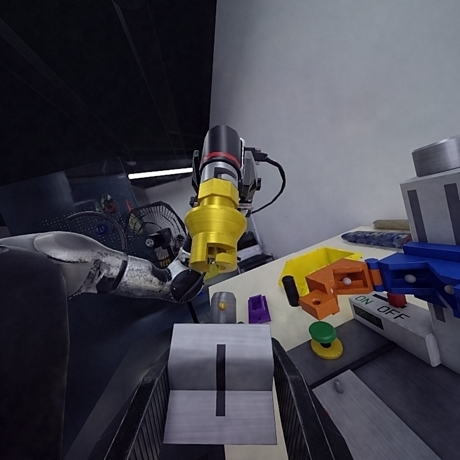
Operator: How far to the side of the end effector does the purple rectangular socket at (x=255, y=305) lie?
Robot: Right: 7.3 cm
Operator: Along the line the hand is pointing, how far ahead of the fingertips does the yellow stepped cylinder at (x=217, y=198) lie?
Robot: About 4.0 cm
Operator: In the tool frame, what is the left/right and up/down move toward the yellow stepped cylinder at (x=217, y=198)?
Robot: Left: 0.5 cm, up: 8.0 cm
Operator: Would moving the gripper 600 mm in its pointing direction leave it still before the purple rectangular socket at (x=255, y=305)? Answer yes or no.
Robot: No
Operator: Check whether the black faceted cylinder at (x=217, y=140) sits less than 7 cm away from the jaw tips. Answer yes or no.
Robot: No
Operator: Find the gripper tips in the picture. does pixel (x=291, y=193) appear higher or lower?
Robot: Higher
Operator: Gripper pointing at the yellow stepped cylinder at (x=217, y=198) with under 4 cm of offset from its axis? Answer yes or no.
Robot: No
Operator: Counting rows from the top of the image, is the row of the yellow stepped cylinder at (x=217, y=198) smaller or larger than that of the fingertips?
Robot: Smaller
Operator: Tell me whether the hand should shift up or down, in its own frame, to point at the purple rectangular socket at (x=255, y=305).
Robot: Down
